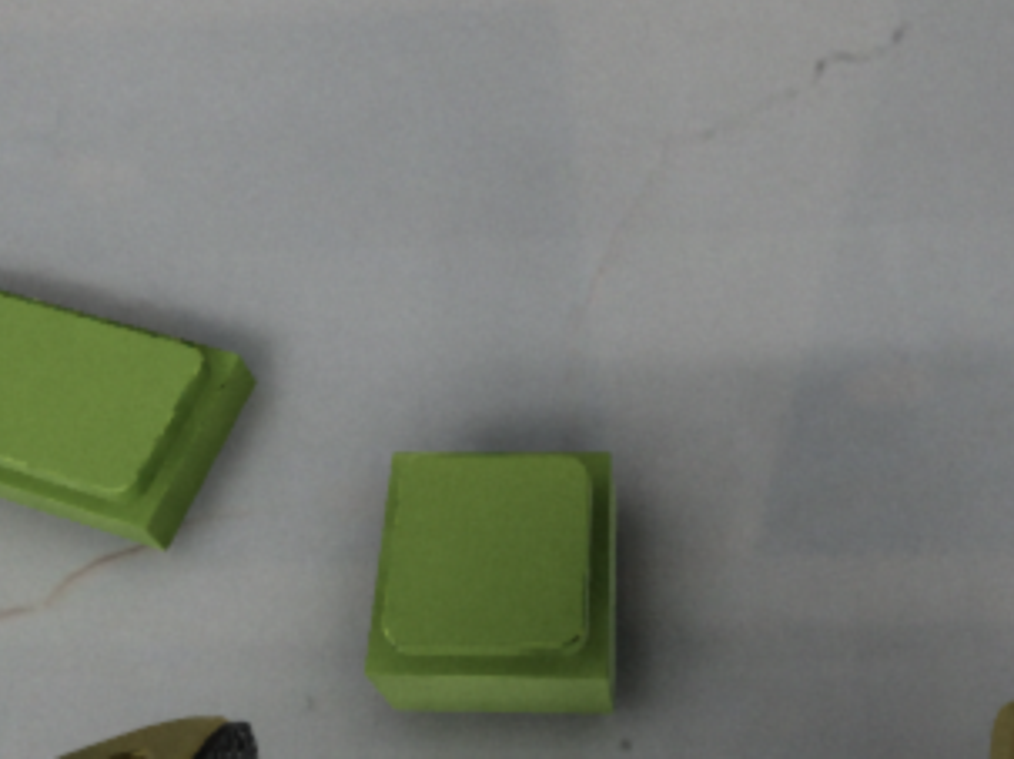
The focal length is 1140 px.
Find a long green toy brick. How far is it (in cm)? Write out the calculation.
Location: (78, 419)
Edges: (4, 497), (65, 308)
Size in the image = √((65 - 4)² + (497 - 308)²) = 199 px
True size ≈ 3.2 cm
Distance = focal length × true size / size in the image = 1140 × 3.2 / 199 = 18.3 cm
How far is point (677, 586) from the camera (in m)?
0.172
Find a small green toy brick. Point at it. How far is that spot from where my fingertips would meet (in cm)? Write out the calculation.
Where the fingertips would meet: at (617, 751), depth ≈ 9.1 cm
Small green toy brick: at (513, 596), depth ≈ 14.8 cm
Forward = object depth - fingertip depth = 14.8 - 9.1 = 5.7 cm
Right of the fingertips ≈ -1.1 cm
Down from the fingertips ≈ 0.4 cm
Total distance = √(forward² + right² + down²) = √(5.7² + (-1.1)² + 0.4²) = 5.8 cm
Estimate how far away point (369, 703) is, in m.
0.166
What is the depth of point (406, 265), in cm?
20.9
